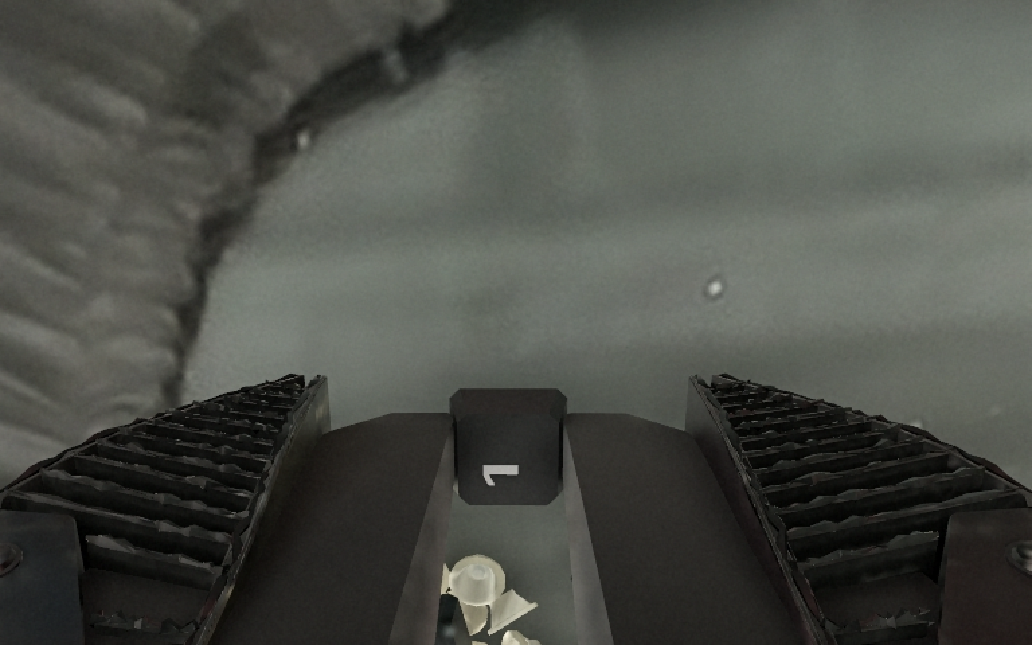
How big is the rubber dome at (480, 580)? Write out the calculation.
Physical size ~ 1.1 cm
Edges: (448, 580), (504, 580)
Apparent size = 504 - 448 = 56 px
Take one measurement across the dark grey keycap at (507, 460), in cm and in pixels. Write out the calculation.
Physical size ~ 1.6 cm
Edges: (507, 388), (507, 504)
Apparent size = 504 - 388 = 116 px
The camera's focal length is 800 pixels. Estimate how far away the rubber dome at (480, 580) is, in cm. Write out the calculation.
Distance = focal length * physical size / apparent size = 800 * 1.1 / 56 = 15.7 cm
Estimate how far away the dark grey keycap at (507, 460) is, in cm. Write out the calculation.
Distance = focal length * physical size / apparent size = 800 * 1.6 / 116 = 11.0 cm
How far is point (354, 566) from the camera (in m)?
0.065
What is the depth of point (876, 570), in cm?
6.2
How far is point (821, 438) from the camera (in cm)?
8.5
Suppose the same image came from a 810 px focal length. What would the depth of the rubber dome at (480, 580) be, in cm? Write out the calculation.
Distance = focal length * physical size / apparent size = 810 * 1.1 / 56 = 15.9 cm
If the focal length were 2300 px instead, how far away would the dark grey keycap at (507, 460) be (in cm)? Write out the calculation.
Distance = focal length * physical size / apparent size = 2300 * 1.6 / 116 = 31.7 cm
